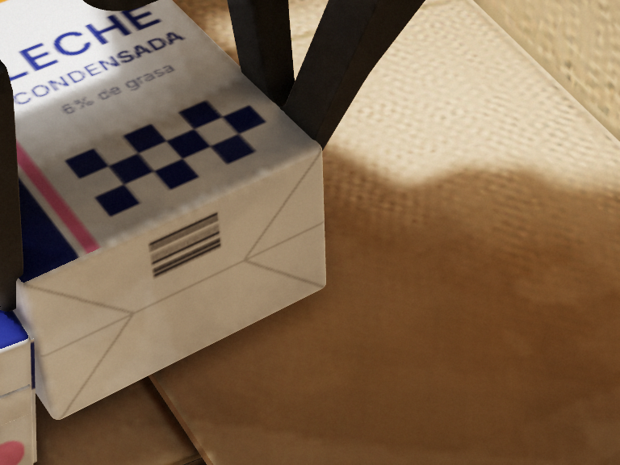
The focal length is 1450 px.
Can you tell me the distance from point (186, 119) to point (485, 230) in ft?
0.32

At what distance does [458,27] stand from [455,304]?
107mm

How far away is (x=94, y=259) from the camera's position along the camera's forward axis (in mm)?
250

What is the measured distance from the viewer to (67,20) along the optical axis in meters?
0.30

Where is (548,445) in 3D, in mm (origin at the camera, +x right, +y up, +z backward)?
(49, -44, -297)

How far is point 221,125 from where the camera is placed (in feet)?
0.89

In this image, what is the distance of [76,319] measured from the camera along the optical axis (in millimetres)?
256

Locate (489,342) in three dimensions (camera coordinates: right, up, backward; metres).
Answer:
(0.039, -0.024, -0.316)

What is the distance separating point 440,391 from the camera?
0.30 metres

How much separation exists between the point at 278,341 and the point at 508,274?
0.06 m

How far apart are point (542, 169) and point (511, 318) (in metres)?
0.05

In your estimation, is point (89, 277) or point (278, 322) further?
point (278, 322)

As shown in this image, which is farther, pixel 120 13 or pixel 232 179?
pixel 120 13

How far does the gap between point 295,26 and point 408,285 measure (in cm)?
9.8

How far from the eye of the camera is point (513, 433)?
0.978ft

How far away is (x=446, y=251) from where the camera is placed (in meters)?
0.34

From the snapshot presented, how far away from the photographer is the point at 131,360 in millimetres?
272

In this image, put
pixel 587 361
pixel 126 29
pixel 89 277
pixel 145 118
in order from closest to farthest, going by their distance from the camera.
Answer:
pixel 89 277 < pixel 145 118 < pixel 126 29 < pixel 587 361

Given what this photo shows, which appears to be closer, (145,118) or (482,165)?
(145,118)

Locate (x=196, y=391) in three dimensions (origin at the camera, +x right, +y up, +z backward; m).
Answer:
(-0.023, -0.032, -0.296)

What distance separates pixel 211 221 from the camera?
0.856ft

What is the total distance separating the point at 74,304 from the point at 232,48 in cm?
14.3

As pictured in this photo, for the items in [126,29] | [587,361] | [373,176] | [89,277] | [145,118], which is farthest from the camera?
[373,176]
